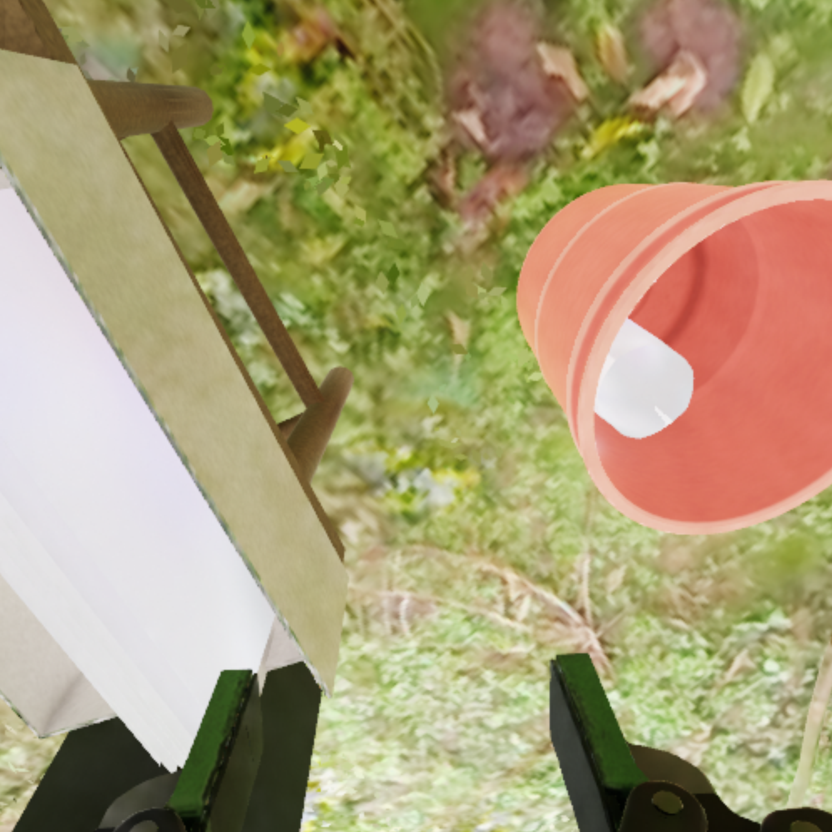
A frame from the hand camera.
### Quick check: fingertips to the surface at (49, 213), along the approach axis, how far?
9.0 centimeters.

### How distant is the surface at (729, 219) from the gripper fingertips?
39.2 centimeters.

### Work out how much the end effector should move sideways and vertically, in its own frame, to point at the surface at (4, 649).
20.7 centimeters left, then 10.1 centimeters down.

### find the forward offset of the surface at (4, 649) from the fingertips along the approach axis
16.4 centimeters.

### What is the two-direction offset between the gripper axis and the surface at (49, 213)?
10.9 centimeters left, then 10.8 centimeters up.

